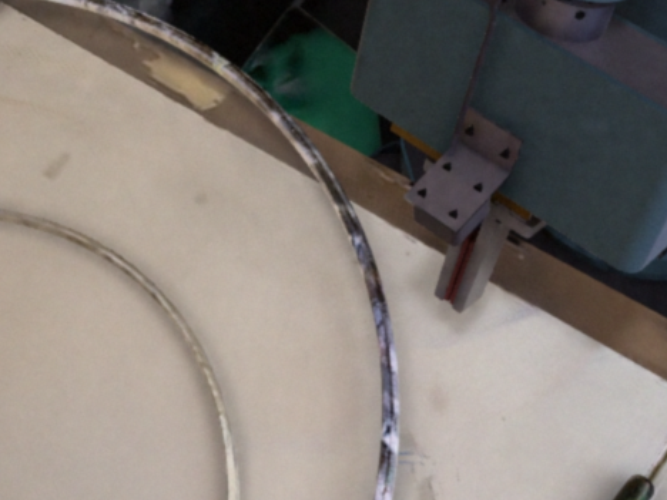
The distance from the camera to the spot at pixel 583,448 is 23.3 in.
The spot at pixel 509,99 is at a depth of 19.6 in.
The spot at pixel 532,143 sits 19.6 in from the camera.
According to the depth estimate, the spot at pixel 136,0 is 59.2 in from the camera.
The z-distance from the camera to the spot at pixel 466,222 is 19.8 in.
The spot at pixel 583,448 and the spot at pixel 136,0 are 41.4 in apart.
